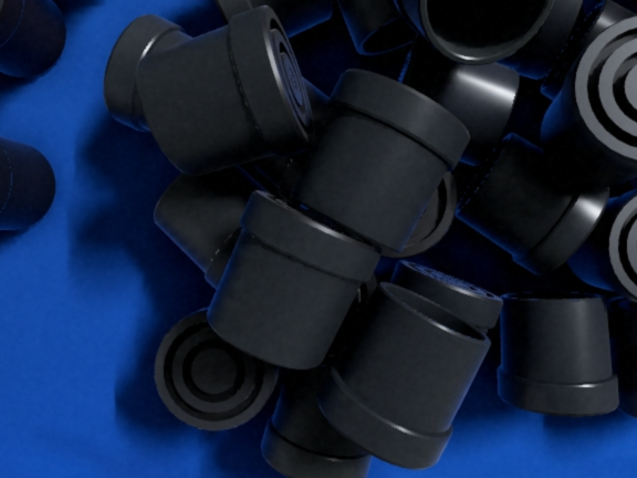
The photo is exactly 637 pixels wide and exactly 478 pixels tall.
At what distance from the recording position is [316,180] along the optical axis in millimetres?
98

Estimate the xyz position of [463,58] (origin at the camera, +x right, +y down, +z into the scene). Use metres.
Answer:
(0.032, -0.040, 0.101)

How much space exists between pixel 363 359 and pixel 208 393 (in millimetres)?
51

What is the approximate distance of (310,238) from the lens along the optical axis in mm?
92

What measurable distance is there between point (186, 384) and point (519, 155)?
10.9cm

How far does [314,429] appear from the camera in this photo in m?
0.125

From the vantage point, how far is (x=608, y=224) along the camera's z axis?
119 mm

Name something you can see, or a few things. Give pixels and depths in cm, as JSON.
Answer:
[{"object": "black cap", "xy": [363, 166], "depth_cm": 9.3}]

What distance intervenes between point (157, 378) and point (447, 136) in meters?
0.097

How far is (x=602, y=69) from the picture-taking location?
0.093 meters

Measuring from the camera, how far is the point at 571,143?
0.343ft

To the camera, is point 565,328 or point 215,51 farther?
point 565,328

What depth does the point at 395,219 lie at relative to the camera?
0.096 m

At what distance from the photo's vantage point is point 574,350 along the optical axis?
0.393ft

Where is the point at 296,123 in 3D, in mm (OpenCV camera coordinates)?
(-4, -24, 99)

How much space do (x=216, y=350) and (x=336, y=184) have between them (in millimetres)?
60

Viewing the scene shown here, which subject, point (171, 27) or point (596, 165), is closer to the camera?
point (596, 165)

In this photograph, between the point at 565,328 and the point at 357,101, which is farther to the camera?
the point at 565,328
